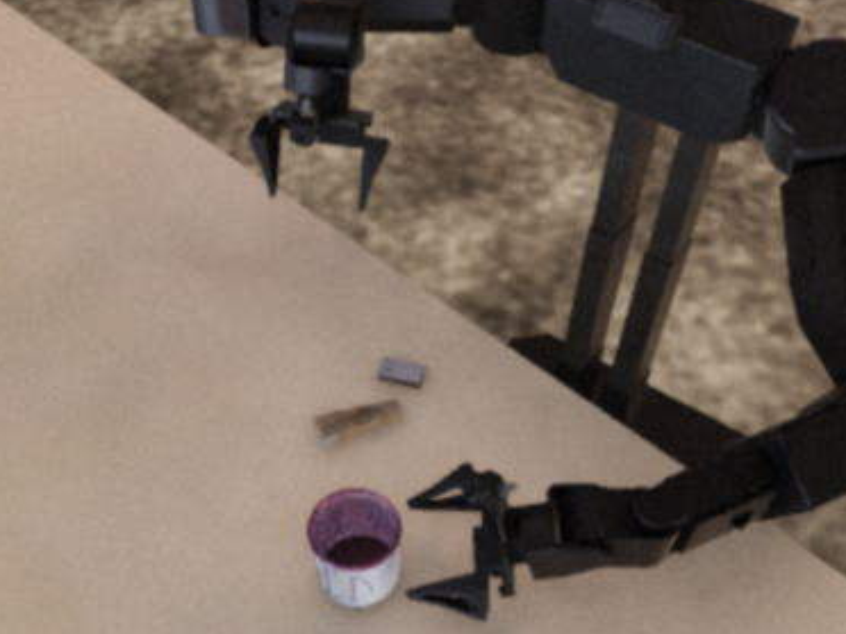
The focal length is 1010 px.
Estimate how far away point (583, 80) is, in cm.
121.1
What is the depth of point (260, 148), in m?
1.096
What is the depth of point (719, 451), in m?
2.127
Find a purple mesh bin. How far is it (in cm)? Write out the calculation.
Position in the image: (362, 539)
Opposite edges: (354, 489), (354, 606)
Apparent size = 606 - 489 = 117 px
Physical size: about 11.9 cm
Distance from the camera = focal length * physical size / apparent size = 1010 * 11.9 / 117 = 102.7 cm
